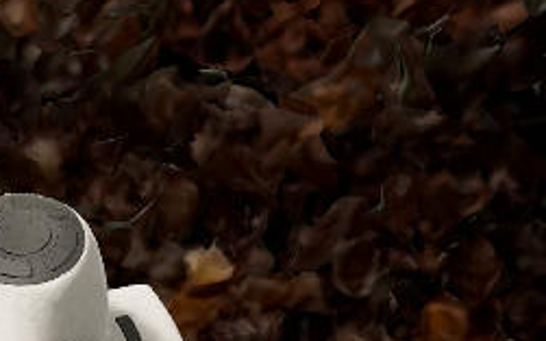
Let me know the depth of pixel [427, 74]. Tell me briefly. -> From the lens, pixel [427, 74] is about 1.95 metres away.
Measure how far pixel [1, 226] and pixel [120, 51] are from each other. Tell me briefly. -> The real-world distance between pixel [1, 226] and pixel [120, 51] is approximately 0.59 metres.
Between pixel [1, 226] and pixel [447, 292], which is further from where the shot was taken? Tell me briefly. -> Checking pixel [447, 292] against pixel [1, 226], the farther from the camera turns out to be pixel [447, 292].
